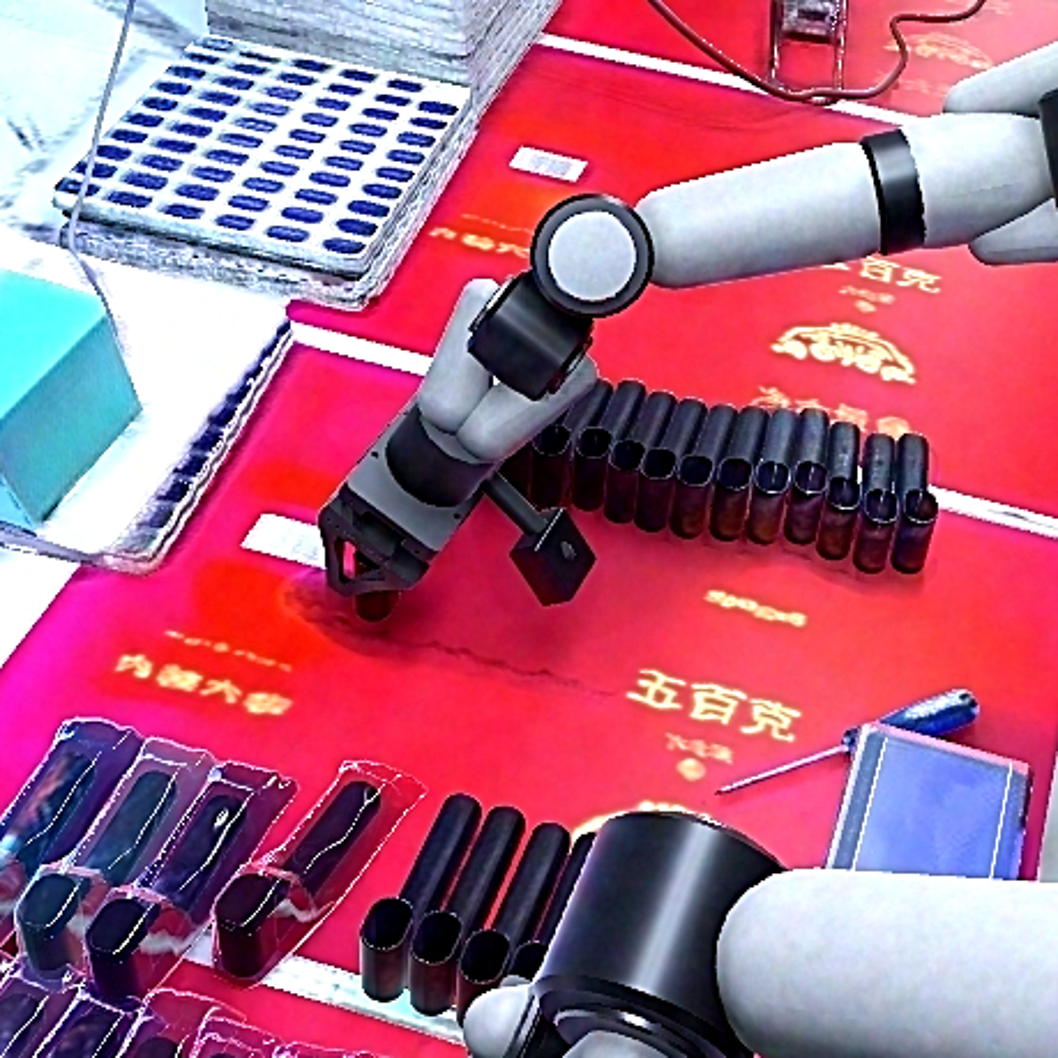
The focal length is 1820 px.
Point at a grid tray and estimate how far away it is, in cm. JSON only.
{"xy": [231, 155], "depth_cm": 140.5}
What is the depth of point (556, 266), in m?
0.93
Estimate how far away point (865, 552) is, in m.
1.19
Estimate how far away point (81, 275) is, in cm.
131.8
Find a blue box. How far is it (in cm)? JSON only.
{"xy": [33, 395], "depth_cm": 110.6}
